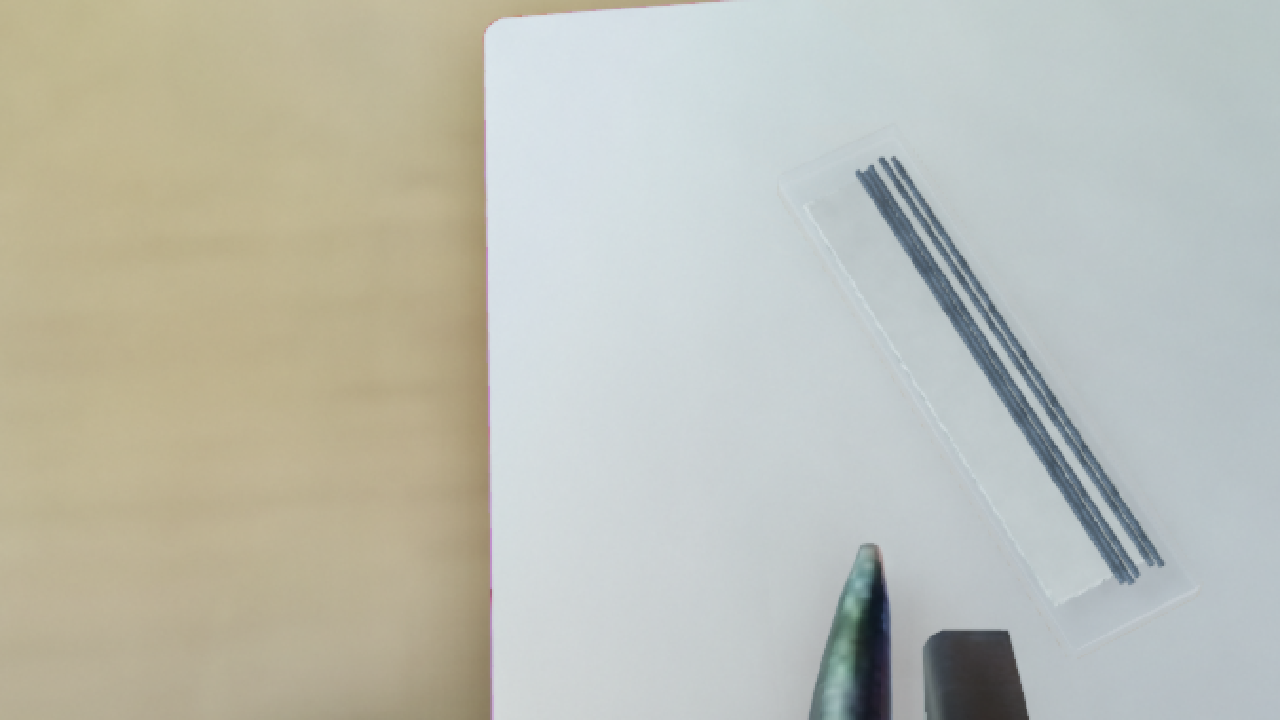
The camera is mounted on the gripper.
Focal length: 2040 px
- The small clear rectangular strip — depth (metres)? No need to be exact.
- 0.22 m
